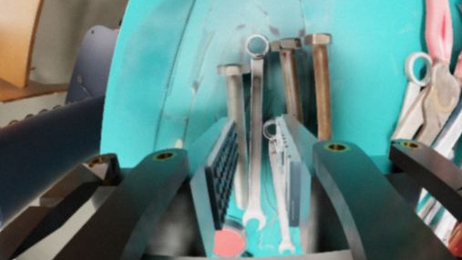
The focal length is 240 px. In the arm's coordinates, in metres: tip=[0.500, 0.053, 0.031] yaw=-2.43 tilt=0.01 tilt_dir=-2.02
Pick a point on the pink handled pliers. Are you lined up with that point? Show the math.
Pink handled pliers: pixel (427, 106)
Going straight down, the gripper lands at: (257, 125)
Offset right in the picture ~ 0.113 m
Offset up in the picture ~ 0.016 m
Picture right, in the arm's axes = (cos(yaw), sin(yaw)) = (cos(-2.43), sin(-2.43)) = (-0.757, -0.653)
Picture up, in the arm's axes = (-sin(yaw), cos(yaw)) = (0.653, -0.757)
Move = offset right * picture right + offset up * picture up = 0.113 * (-0.757, -0.653) + 0.016 * (0.653, -0.757) = (-0.075, -0.086) m
New position = tip + move = (0.500, 0.053) + (-0.075, -0.086) = (0.425, -0.033) m
Distance to move = sqrt((-0.075)**2 + (-0.086)**2) = 0.114 m
Lined up (within 0.02 m)? 0.114 >= 0.02, so no
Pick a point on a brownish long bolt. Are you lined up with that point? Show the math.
Brownish long bolt: pixel (294, 109)
Going straight down, the gripper lands at: (257, 125)
Offset right in the picture ~ 0.023 m
Offset up in the picture ~ 0.011 m
Picture right, in the arm's axes = (cos(yaw), sin(yaw)) = (cos(-2.43), sin(-2.43)) = (-0.757, -0.653)
Picture up, in the arm's axes = (-sin(yaw), cos(yaw)) = (0.653, -0.757)
Move = offset right * picture right + offset up * picture up = 0.023 * (-0.757, -0.653) + 0.011 * (0.653, -0.757) = (-0.010, -0.023) m
New position = tip + move = (0.500, 0.053) + (-0.010, -0.023) = (0.490, 0.030) m
Distance to move = sqrt((-0.010)**2 + (-0.023)**2) = 0.025 m
Lined up (within 0.02 m)? 0.025 >= 0.02, so no
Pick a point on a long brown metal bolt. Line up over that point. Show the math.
Long brown metal bolt: pixel (321, 67)
Going straight down, the gripper lands at: (257, 125)
Offset right in the picture ~ 0.039 m
Offset up in the picture ~ 0.035 m
Picture right, in the arm's axes = (cos(yaw), sin(yaw)) = (cos(-2.43), sin(-2.43)) = (-0.757, -0.653)
Picture up, in the arm's axes = (-sin(yaw), cos(yaw)) = (0.653, -0.757)
Move = offset right * picture right + offset up * picture up = 0.039 * (-0.757, -0.653) + 0.035 * (0.653, -0.757) = (-0.007, -0.052) m
New position = tip + move = (0.500, 0.053) + (-0.007, -0.052) = (0.493, 0.001) m
Distance to move = sqrt((-0.007)**2 + (-0.052)**2) = 0.052 m
Already lined up (within 0.02 m)? 0.052 >= 0.02, so no
